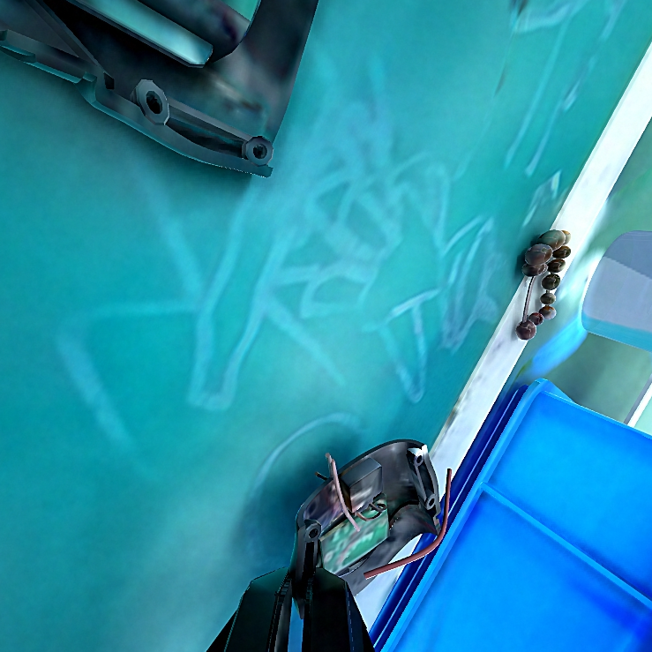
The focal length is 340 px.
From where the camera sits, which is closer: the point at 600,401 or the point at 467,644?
the point at 467,644

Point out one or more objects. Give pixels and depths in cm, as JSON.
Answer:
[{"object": "open plastic casing", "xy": [393, 511], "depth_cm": 11.8}, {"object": "brown bead string", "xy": [556, 245], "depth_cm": 14.3}]

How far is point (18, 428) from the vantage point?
2.54 inches

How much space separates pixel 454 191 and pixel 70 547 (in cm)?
14.5

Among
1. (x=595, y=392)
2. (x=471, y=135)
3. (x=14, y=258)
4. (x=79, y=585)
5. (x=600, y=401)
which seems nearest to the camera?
(x=14, y=258)

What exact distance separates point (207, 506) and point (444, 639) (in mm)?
175

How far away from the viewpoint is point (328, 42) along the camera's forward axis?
0.242 feet

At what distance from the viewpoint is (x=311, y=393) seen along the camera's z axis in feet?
0.344

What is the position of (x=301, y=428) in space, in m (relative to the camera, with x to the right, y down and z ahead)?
(-0.008, 0.033, 0.108)

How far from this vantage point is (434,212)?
0.359 ft

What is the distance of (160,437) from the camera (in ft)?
0.268

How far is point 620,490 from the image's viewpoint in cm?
15.3

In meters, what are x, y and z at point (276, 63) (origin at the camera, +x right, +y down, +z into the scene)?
(-0.010, -0.052, 0.067)

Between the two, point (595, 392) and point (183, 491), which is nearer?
point (183, 491)

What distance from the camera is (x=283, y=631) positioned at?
6.7 cm

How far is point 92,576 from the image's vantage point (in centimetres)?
8.4

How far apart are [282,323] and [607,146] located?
0.177 meters

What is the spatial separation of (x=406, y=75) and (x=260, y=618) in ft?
0.410
